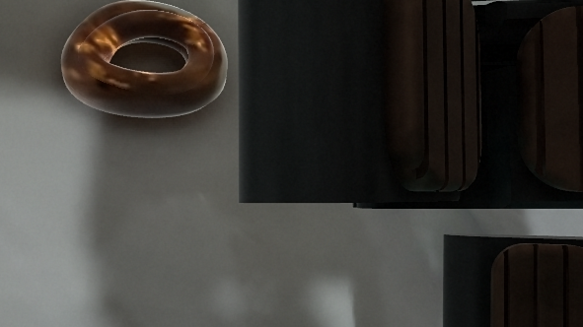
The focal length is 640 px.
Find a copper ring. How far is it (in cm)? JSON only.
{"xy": [165, 94], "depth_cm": 15.3}
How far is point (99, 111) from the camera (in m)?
0.156
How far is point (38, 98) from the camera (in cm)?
15.0
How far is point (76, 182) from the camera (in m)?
0.142
